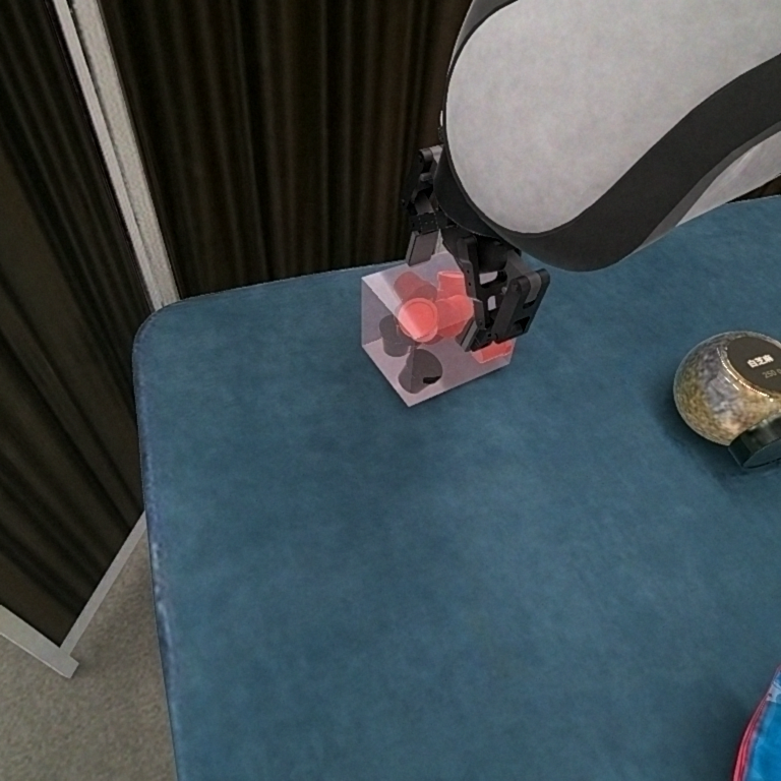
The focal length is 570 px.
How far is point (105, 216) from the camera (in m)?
0.760
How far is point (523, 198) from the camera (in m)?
0.177
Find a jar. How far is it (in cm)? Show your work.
Location: (726, 395)
Opposite edges: (727, 332), (727, 445)
Size in the image = 445 − 332 = 113 px
Actual size ≈ 9.4 cm
Depth = focal length × actual size / size in the image = 570 × 9.4 / 113 = 47.4 cm
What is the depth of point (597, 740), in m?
0.354
